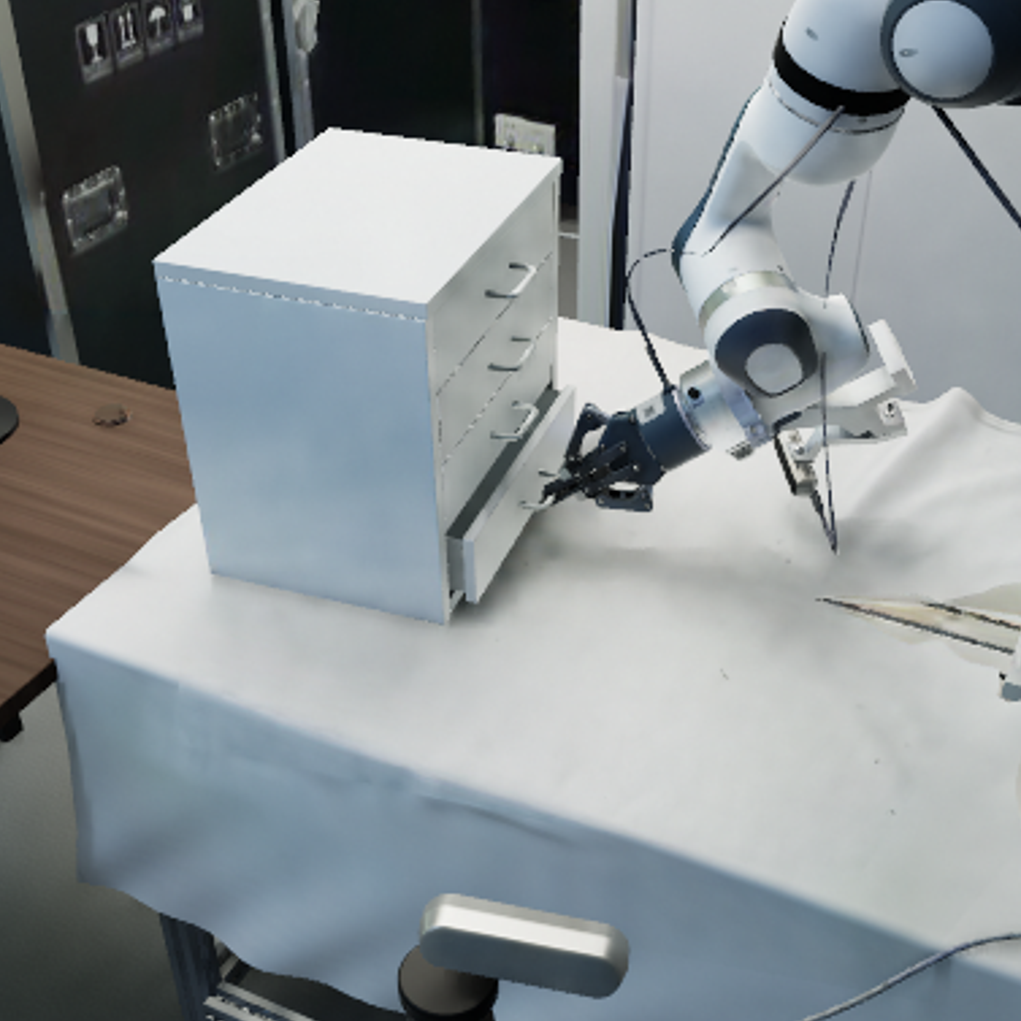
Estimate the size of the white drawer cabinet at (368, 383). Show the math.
Actual size ≈ 50.5 cm
Edges: (351, 130), (385, 611)
Size in pixels = √((385 − 351)² + (611 − 130)²) = 482 px
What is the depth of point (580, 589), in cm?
145.9
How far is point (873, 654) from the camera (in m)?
1.38
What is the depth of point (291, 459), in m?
1.35
